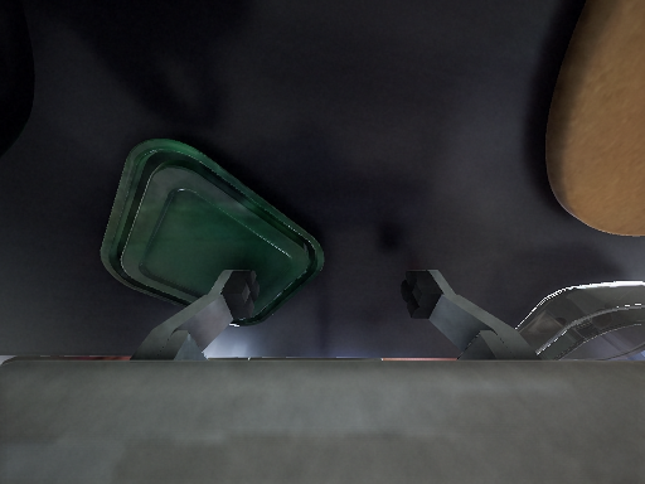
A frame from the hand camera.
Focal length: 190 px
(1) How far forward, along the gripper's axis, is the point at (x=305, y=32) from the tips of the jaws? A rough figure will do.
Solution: 1 cm
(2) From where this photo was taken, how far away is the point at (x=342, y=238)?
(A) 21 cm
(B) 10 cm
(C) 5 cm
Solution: B
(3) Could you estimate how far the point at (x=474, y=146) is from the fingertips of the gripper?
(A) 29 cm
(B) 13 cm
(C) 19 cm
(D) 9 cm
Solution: D
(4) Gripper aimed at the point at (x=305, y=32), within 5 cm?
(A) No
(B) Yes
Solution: A
